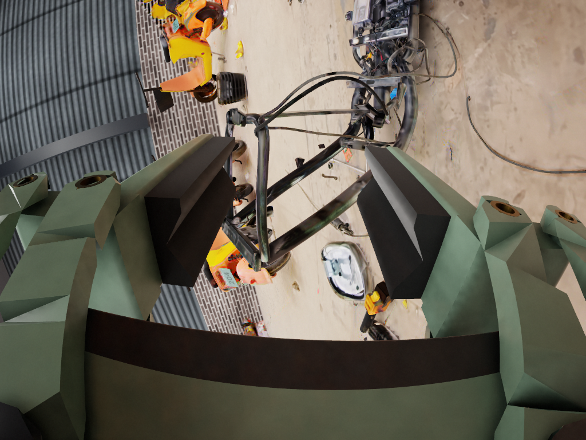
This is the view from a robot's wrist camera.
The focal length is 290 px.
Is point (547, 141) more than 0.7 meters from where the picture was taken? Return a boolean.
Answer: False
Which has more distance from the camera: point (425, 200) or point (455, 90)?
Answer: point (455, 90)
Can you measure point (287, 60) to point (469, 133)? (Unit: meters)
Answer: 1.098
